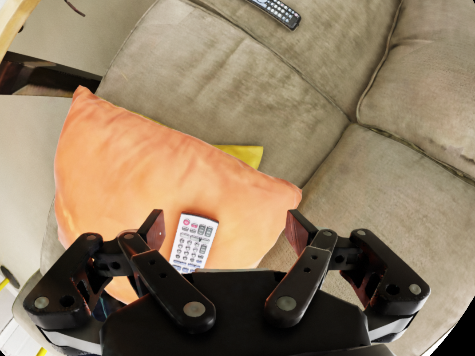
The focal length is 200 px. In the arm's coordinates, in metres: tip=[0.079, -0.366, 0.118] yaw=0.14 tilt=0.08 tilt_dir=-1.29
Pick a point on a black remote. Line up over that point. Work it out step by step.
Black remote: pixel (288, 14)
Spot straight below the gripper: (220, 166)
Error right in the image ≈ 0.154 m
Error up in the image ≈ 0.304 m
Image right, in the arm's axes = (cos(yaw), sin(yaw)) = (cos(0.14), sin(0.14)) = (0.990, 0.140)
Image up, in the arm's axes = (-sin(yaw), cos(yaw)) = (-0.140, 0.990)
Move = error right × image right + error up × image up = 0.154 × (0.990, 0.140) + 0.304 × (-0.140, 0.990) = (0.110, 0.323) m
Goal = tip + move = (0.079, -0.366) + (0.110, 0.323) = (0.189, -0.043) m
Length of the move = √(0.110² + 0.323²) = 0.341 m
Lined up to begin with (within 0.02 m)? 0.341 ≥ 0.02, so no
